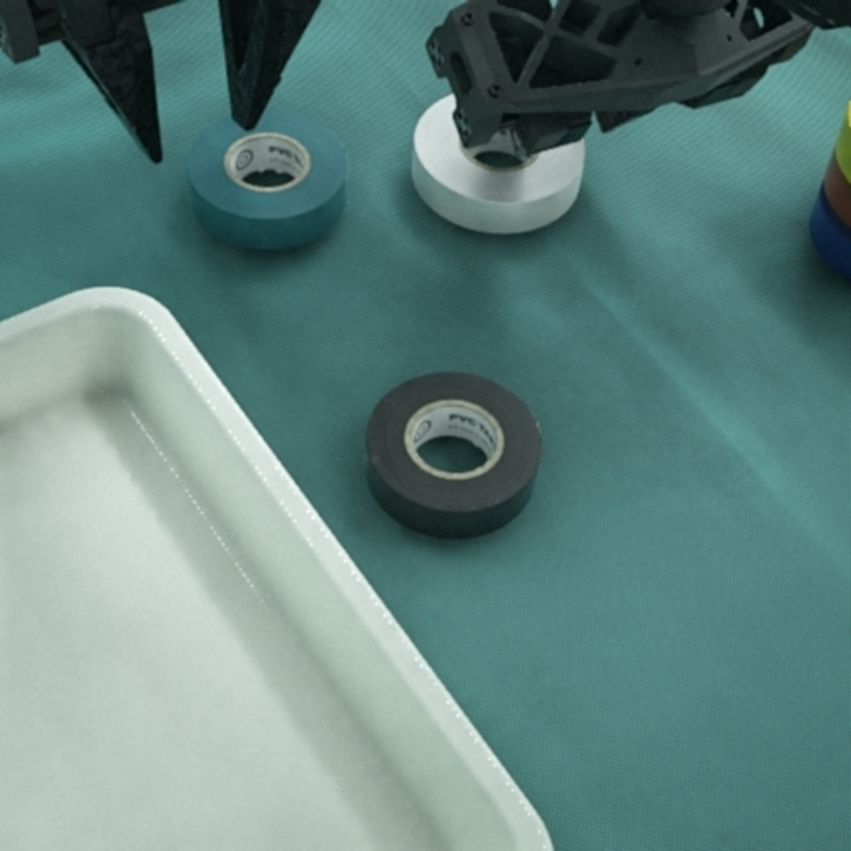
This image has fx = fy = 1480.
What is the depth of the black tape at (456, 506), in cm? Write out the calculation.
Real span ≈ 6.6 cm
Edges: (364, 456), (541, 456)
Apparent span = 541 - 364 = 177 px
Distance = focal length * real span / apparent span = 1480 * 6.6 / 177 = 55.2 cm
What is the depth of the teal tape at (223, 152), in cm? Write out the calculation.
Real span ≈ 6.8 cm
Edges: (188, 179), (347, 179)
Apparent span = 347 - 188 = 159 px
Distance = focal length * real span / apparent span = 1480 * 6.8 / 159 = 63.3 cm
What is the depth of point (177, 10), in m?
0.74
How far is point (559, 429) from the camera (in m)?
0.59
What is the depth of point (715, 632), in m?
0.54
